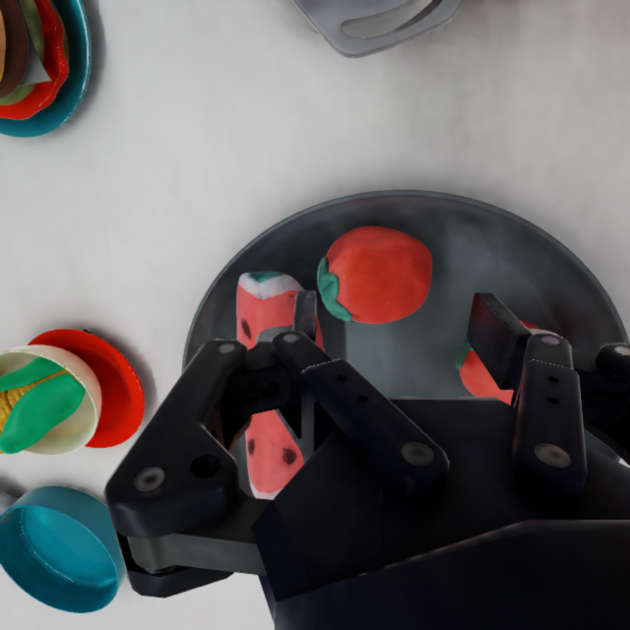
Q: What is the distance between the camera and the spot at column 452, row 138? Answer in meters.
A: The z-distance from the camera to the spot at column 452, row 138 is 0.218 meters.
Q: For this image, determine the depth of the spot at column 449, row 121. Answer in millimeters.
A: The depth of the spot at column 449, row 121 is 216 millimeters.
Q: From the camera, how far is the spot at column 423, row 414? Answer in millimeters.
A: The z-distance from the camera to the spot at column 423, row 414 is 99 millimeters.
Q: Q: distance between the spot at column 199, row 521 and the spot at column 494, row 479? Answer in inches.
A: From the spot at column 199, row 521 to the spot at column 494, row 479 it is 2.2 inches.
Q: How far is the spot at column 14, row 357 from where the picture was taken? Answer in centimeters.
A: From the lens, the spot at column 14, row 357 is about 28.4 centimeters away.
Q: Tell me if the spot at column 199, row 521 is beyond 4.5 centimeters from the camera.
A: yes
